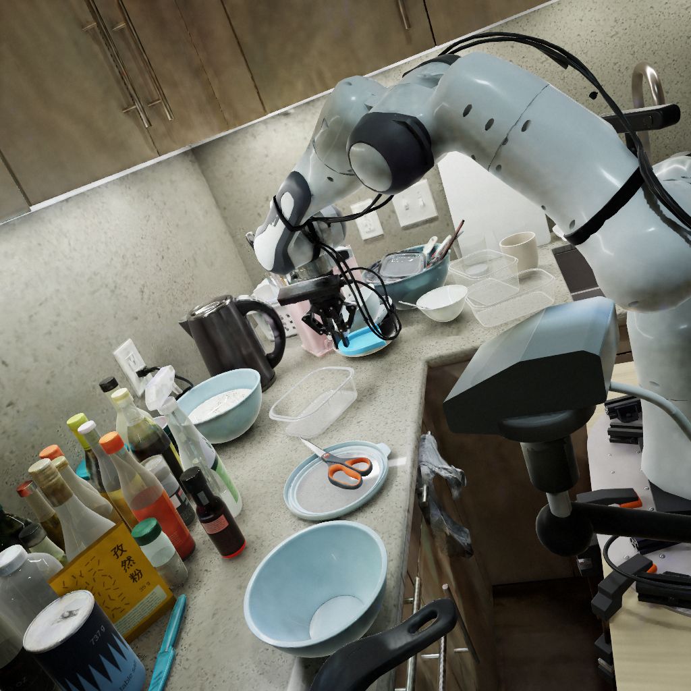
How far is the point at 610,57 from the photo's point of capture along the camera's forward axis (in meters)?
1.471

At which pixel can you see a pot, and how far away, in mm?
[380, 654], 479 mm

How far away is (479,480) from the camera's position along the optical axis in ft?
4.691

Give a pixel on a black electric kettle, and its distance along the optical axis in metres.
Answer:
(222, 324), 1.340 metres

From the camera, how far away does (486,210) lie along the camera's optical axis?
1642 millimetres

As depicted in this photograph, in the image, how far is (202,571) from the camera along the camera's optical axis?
90.1cm

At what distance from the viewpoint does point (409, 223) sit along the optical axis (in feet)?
5.760

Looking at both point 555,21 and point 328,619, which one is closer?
point 328,619

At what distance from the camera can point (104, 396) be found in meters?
1.175

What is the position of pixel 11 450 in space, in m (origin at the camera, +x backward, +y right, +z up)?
(-0.946, -0.555, -0.174)

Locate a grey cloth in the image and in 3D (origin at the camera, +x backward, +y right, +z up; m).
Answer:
[445, 535], at (-1.049, 0.183, -0.350)

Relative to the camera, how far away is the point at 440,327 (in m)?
1.387

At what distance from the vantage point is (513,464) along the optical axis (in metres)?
1.390

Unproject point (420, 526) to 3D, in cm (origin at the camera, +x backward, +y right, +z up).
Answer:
(-104.6, 13.7, -33.2)

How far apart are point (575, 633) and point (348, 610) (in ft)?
3.491

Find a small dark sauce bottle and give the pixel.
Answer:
[223,536]

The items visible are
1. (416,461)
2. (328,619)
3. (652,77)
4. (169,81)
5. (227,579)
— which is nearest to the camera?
(328,619)

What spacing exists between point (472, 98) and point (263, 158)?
1.234m

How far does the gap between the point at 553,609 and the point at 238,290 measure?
4.351ft

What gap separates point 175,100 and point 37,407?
25.70 inches

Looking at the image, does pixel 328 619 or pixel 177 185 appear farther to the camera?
pixel 177 185
